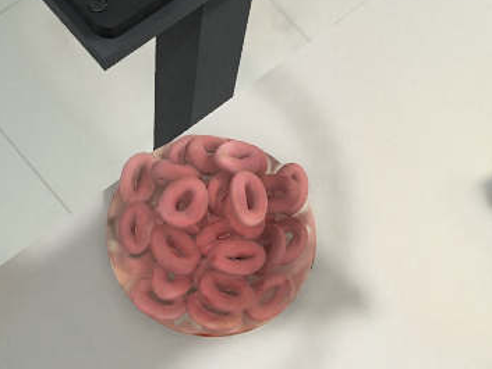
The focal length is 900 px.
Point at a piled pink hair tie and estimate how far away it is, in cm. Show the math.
Position in the image: (134, 213)
Edge pixels: (128, 251), (144, 202)
Span in the image = √((144 - 128)² + (251 - 202)²) = 52 px
Real span ≈ 2.4 cm
Distance = focal length · real span / span in the image = 900 · 2.4 / 52 = 41.5 cm
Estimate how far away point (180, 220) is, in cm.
40.6
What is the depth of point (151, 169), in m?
0.421
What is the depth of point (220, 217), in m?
0.424
